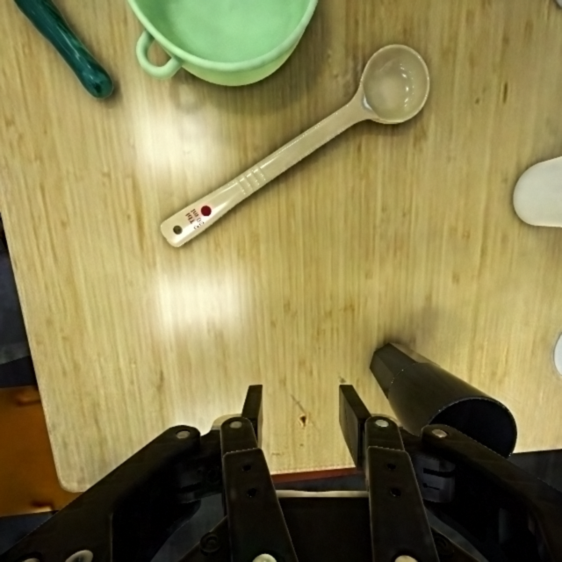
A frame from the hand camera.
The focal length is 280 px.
depth reading for the dark green rod at (98, 76)	24.3 centimetres
the beige spoon at (392, 97) distance from lens	28.1 centimetres
the point at (467, 481) to the dark green rod at (98, 76) straight line	36.0 centimetres
depth to the point at (435, 197)	30.6 centimetres
sensor-to-point at (2, 145) distance	26.8 centimetres
